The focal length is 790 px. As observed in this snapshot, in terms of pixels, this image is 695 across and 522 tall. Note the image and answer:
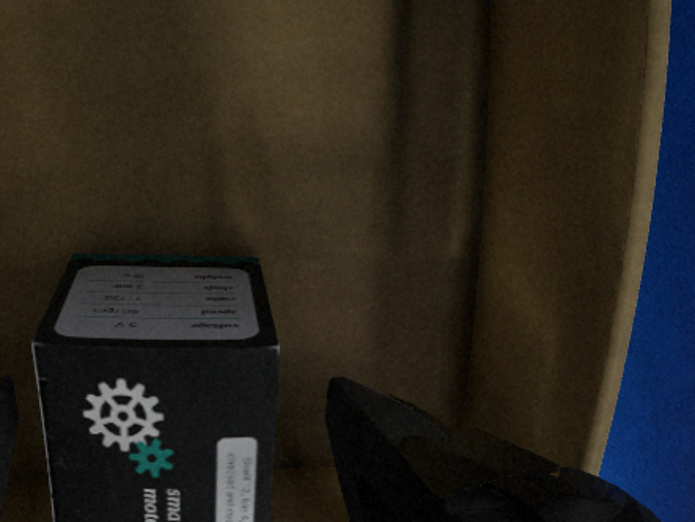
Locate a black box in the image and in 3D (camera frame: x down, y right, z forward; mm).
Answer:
[132,441], at (34, -41, 145)

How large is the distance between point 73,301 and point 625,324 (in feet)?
0.359

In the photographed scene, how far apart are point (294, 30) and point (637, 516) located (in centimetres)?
13.3

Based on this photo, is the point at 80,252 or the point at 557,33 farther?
the point at 80,252

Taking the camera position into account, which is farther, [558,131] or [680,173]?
[680,173]

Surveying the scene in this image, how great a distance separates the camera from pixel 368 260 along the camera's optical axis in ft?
0.663

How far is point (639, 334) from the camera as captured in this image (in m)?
0.228

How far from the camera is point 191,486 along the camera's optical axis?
0.151m

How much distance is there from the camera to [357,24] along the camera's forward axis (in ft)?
0.602

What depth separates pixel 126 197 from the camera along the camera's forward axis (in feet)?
0.610

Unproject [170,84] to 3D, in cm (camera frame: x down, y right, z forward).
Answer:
(-4.2, -4.0, 18.0)

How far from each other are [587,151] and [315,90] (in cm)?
6.9

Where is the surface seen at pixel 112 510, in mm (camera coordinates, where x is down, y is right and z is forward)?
(50, -47, 150)

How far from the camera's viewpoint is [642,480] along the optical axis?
9.70 inches

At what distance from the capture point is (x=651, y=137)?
0.130m

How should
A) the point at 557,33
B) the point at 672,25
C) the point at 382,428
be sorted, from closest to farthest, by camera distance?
1. the point at 382,428
2. the point at 557,33
3. the point at 672,25

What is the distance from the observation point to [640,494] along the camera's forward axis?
248mm
